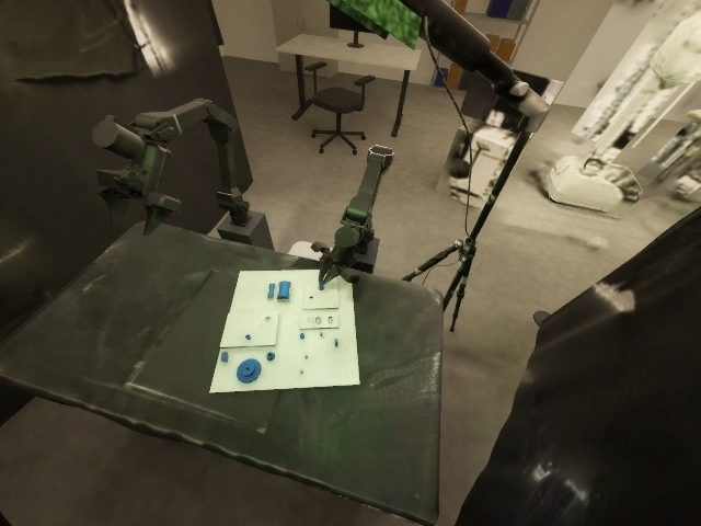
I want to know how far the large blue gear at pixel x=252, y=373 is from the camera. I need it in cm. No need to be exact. about 67 cm
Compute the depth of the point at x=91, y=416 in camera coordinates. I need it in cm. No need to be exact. about 123 cm
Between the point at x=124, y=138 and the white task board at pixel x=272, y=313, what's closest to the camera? the point at x=124, y=138
